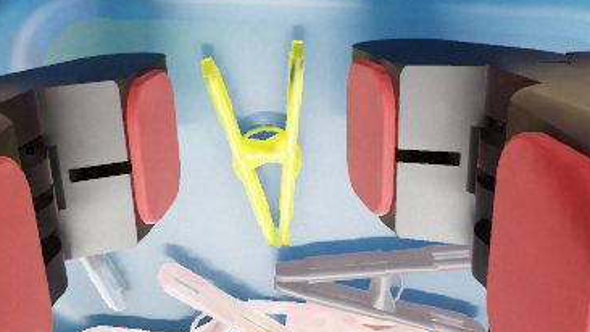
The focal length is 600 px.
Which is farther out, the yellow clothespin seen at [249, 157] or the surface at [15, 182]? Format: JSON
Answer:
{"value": "yellow clothespin seen at [249, 157]"}
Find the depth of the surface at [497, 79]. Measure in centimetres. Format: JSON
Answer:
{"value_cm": 10.7}
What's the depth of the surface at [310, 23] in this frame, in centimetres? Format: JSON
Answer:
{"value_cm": 19.0}
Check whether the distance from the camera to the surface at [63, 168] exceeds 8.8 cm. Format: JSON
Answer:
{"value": true}
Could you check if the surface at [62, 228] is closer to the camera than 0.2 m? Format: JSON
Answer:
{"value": true}
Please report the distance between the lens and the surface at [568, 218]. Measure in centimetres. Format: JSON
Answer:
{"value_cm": 6.9}
